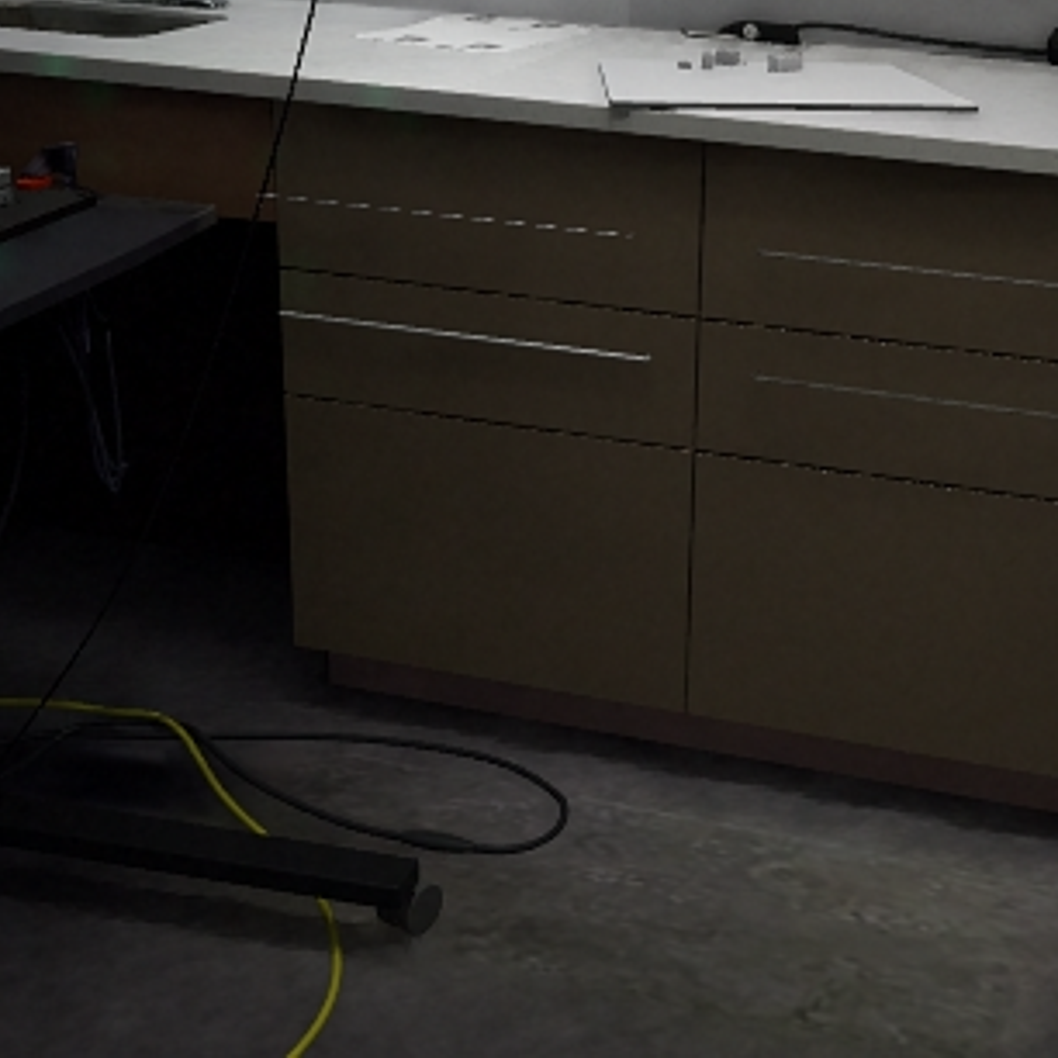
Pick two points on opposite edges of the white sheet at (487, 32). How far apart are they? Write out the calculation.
Physical size ≈ 31.0 cm
Endpoints: (367, 32), (590, 32)
Apparent size = 590 − 367 = 223 px
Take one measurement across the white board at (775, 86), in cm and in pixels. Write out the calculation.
Physical size ≈ 41.1 cm
Endpoints: (605, 83), (940, 89)
Apparent size = √((940 − 605)² + (89 − 83)²) = 335 px
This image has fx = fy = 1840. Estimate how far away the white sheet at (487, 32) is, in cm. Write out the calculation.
Depth = focal length × physical size ÷ apparent size = 1840 × 31.0 ÷ 223 = 255.8 cm
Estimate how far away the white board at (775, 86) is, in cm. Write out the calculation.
Depth = focal length × physical size ÷ apparent size = 1840 × 41.1 ÷ 335 = 225.7 cm
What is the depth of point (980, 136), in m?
2.020
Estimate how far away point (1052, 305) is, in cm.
204.7
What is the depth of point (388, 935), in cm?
202.4
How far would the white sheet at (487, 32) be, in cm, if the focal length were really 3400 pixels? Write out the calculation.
Depth = focal length × physical size ÷ apparent size = 3400 × 31.0 ÷ 223 = 472.6 cm
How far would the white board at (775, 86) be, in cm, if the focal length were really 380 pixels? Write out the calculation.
Depth = focal length × physical size ÷ apparent size = 380 × 41.1 ÷ 335 = 46.6 cm
